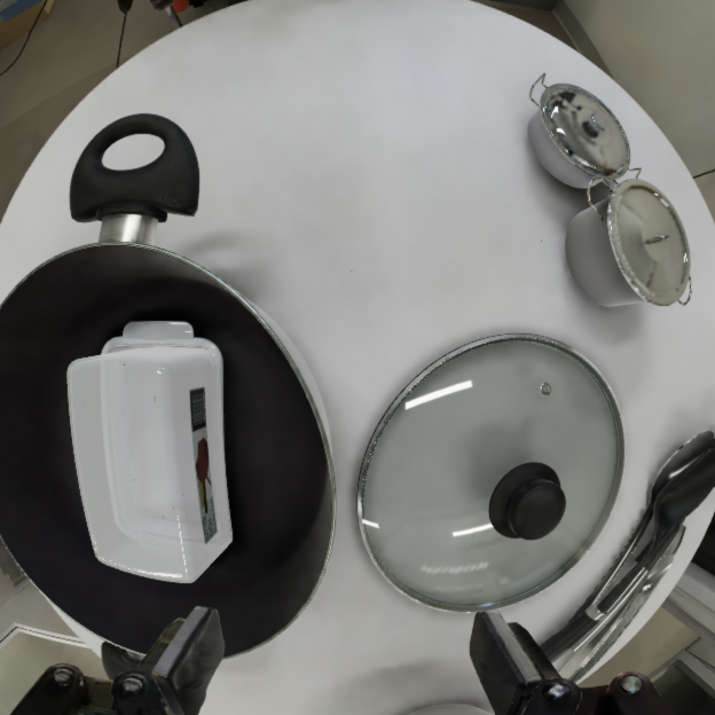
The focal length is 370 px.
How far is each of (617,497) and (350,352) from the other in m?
0.281

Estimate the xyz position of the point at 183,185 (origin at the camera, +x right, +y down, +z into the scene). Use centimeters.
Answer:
(-8.3, -8.3, 15.1)

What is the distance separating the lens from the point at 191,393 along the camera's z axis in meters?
0.193

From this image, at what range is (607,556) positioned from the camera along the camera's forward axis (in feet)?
0.930

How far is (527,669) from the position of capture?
0.063 m

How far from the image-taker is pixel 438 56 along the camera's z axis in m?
0.261

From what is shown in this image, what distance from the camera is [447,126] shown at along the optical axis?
263 mm

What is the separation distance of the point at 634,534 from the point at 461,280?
12.65 inches

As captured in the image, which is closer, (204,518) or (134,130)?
(134,130)

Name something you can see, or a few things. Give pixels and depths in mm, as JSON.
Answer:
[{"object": "metal utensil", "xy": [575, 662], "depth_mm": 271}, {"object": "round metal lid", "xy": [662, 259], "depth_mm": 205}, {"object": "glass lid", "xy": [486, 527], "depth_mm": 240}, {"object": "black cooking spoon", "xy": [693, 479], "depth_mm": 267}, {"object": "small short pot", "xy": [572, 170], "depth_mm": 246}, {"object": "shiny round lid", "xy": [567, 120], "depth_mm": 225}]

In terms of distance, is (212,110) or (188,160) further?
(212,110)

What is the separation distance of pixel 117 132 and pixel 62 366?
188 millimetres

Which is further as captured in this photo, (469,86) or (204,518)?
(469,86)

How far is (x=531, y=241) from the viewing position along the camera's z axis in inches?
10.60

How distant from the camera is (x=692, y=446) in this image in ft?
0.875

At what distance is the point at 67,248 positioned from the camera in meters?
0.245

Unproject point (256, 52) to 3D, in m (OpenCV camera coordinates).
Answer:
(-0.093, -0.281, 0.251)

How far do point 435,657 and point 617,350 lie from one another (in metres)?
0.338
